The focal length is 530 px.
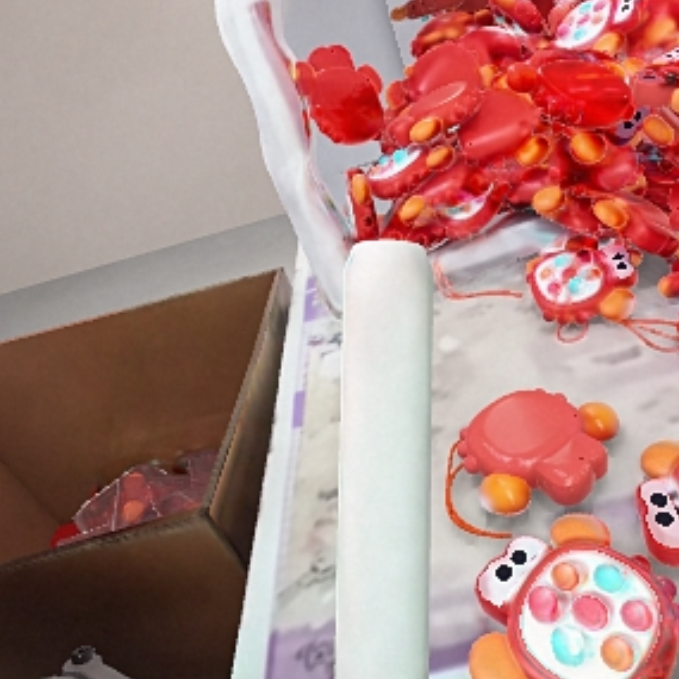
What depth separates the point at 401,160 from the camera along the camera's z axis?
52.7 cm

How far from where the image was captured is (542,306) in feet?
1.594

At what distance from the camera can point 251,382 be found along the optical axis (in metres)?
0.516

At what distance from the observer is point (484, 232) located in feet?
1.903

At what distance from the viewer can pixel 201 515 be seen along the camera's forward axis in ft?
1.251

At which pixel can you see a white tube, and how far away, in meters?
[399,422], 0.083 meters

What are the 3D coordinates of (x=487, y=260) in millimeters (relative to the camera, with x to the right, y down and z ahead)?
(182, -92, 596)

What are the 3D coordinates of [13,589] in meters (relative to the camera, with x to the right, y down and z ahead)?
(-0.230, 0.182, 0.420)

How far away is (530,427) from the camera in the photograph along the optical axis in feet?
1.150

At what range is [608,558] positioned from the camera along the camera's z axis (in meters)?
0.266

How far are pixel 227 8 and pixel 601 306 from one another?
0.426 meters

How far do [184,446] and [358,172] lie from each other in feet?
1.819

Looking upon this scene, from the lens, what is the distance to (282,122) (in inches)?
20.01
